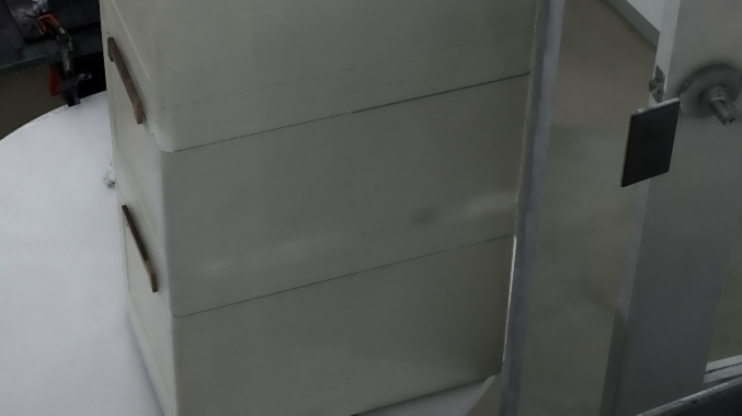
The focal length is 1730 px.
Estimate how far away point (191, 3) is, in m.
1.861
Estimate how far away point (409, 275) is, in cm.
223.6
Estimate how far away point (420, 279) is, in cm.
224.8
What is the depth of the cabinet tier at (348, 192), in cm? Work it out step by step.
True size: about 52.4 cm
Opposite edges: (113, 163), (517, 213)
Size in the image = sqrt((517 - 113)^2 + (213 - 163)^2) = 407 px
Depth = focal length * true size / size in the image = 1730 * 52.4 / 407 = 222.7 cm
